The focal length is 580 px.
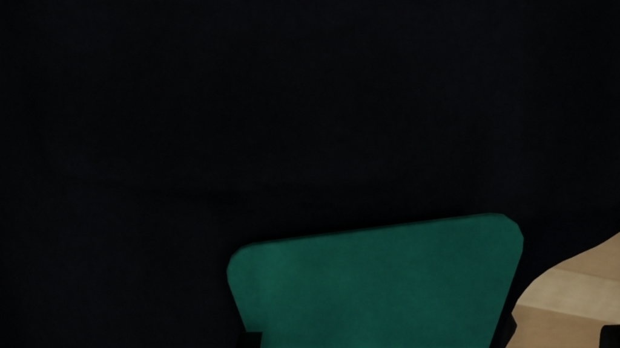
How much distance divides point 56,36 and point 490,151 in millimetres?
129

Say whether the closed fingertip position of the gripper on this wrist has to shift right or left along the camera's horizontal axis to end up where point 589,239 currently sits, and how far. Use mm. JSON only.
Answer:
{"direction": "right", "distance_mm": 65}

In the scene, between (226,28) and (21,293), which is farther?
(21,293)

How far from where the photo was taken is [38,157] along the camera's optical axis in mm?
176

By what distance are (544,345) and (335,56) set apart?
9.23 inches

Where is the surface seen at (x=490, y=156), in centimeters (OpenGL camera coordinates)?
(5.4, 0.5, -17.4)

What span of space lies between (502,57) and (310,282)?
83mm

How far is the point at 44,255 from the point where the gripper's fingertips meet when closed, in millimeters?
114

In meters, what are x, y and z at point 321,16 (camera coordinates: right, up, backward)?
(0.003, 0.041, -0.153)

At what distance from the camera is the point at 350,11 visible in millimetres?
153

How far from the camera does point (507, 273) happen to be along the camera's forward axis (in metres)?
0.15

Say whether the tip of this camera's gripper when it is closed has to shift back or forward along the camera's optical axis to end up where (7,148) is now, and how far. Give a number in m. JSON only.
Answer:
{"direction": "forward", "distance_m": 0.020}

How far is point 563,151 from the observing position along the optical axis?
18.0cm

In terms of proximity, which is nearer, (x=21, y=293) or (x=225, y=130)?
(x=225, y=130)

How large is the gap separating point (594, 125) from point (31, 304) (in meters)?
0.18

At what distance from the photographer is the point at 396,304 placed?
15.5cm

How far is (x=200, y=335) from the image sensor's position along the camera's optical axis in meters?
0.16

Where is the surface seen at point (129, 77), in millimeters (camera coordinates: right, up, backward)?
(-49, 26, -157)

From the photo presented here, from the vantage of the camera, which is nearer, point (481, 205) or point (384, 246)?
point (384, 246)

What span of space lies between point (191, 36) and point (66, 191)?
0.06 meters

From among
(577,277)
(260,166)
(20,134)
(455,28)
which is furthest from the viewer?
(577,277)

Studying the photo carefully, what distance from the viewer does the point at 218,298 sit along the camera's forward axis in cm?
16.2

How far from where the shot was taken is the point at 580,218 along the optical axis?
190mm

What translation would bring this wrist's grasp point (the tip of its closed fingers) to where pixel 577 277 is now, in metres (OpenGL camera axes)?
(0.100, -0.005, -0.124)

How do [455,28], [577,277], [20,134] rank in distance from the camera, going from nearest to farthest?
1. [455,28]
2. [20,134]
3. [577,277]

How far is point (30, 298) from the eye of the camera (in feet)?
0.59
